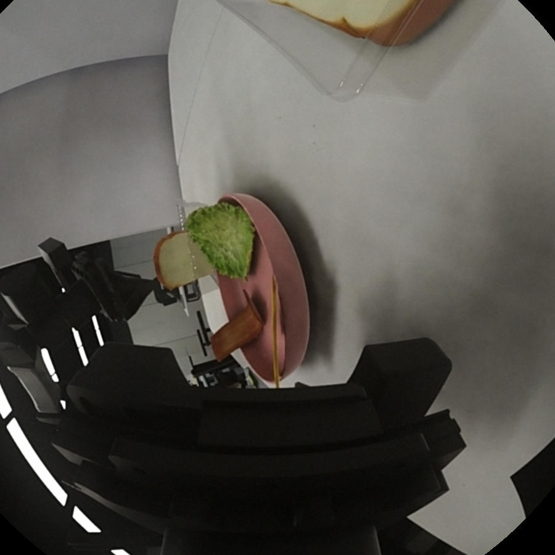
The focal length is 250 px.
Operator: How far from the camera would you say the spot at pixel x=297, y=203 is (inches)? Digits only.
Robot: 7.5
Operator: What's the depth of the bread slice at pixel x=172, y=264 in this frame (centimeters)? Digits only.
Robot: 42.4
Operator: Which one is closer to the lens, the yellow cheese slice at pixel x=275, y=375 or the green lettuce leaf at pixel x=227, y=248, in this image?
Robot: yellow cheese slice
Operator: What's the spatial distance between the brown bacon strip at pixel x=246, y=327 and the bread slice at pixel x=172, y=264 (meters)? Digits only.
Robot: 0.196
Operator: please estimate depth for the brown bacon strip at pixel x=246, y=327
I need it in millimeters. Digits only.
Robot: 333
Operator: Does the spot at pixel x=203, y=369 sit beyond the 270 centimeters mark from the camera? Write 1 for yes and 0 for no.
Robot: 0
